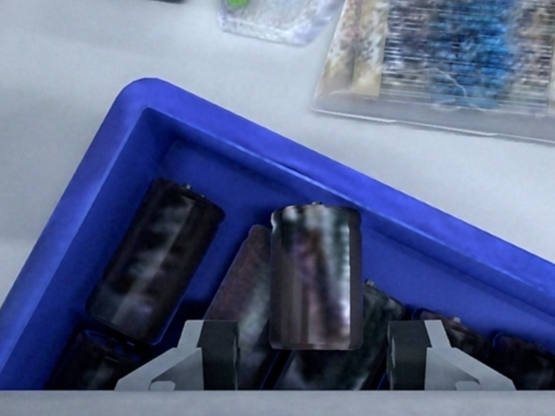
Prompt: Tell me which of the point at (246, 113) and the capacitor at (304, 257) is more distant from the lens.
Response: The point at (246, 113), I'd say.

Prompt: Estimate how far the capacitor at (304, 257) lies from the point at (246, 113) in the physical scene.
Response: Approximately 8.4 centimetres.

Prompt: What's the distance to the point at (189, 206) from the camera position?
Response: Its depth is about 23.4 centimetres.

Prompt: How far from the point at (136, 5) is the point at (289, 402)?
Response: Around 18.4 centimetres, point to point.

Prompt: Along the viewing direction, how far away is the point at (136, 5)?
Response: 27.8 centimetres.

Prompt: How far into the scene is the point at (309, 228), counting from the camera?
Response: 20.5 centimetres.

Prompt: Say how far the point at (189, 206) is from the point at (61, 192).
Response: roughly 6.1 centimetres

